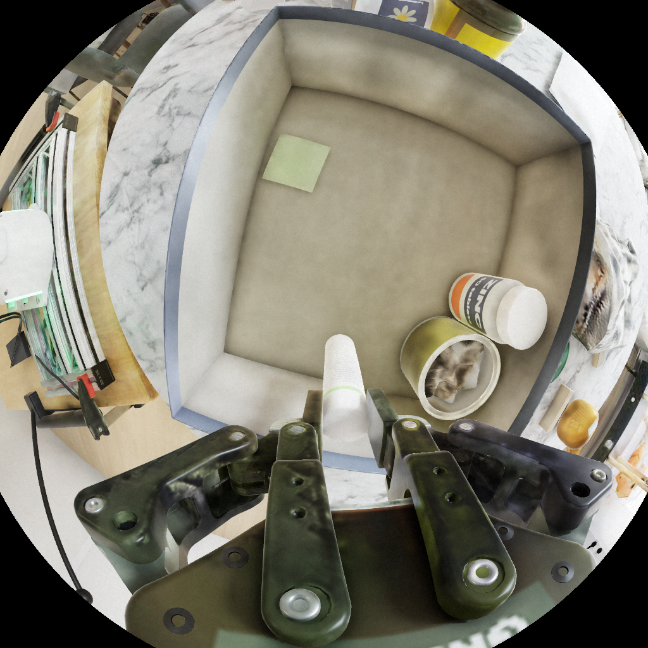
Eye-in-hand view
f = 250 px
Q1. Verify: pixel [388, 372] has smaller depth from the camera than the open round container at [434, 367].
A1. no

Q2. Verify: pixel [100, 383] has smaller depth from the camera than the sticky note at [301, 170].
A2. no

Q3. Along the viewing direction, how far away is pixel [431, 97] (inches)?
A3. around 5.8 in

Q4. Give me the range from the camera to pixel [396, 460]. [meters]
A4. around 0.064 m

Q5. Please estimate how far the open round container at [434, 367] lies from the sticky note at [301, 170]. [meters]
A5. around 0.218 m

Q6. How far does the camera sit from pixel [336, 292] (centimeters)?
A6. around 23.5 cm

